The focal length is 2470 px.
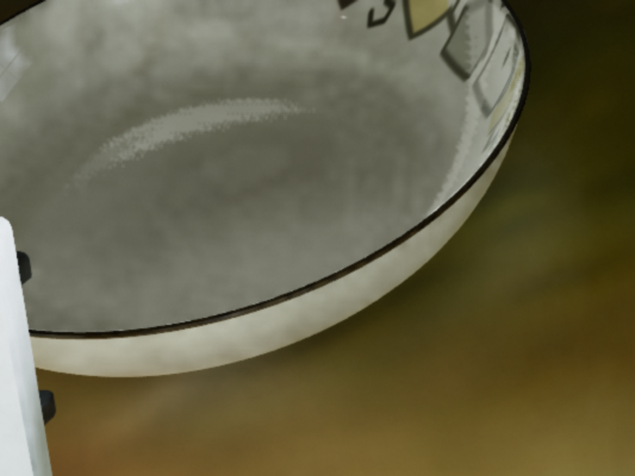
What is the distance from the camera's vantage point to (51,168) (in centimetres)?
77.3

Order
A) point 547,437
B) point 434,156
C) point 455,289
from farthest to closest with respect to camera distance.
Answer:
1. point 434,156
2. point 455,289
3. point 547,437

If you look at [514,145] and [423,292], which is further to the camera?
[514,145]

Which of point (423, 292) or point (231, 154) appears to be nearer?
point (423, 292)

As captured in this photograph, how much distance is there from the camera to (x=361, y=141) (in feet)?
2.46

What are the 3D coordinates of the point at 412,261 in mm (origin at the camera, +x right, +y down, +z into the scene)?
(25, 6, 660)

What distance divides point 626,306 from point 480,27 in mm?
118

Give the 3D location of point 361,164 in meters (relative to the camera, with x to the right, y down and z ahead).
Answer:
(0.013, -0.022, 0.738)

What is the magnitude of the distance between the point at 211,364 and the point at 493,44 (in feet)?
0.46

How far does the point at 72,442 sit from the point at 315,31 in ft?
0.60

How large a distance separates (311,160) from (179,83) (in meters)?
0.07

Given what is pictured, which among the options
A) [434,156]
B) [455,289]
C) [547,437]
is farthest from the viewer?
[434,156]

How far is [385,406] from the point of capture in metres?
0.65

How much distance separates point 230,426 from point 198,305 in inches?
2.01

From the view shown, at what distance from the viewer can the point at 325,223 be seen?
28.27 inches

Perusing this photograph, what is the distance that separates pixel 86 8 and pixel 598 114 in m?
0.17

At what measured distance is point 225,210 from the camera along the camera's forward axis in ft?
2.41

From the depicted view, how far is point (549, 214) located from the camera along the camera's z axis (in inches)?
27.70

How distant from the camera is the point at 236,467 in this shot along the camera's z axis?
0.65m

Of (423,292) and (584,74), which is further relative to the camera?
(584,74)

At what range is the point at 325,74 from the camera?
2.560 ft

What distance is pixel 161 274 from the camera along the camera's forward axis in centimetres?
71.5

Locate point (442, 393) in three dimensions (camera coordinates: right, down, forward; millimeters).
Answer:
(33, 41, 651)
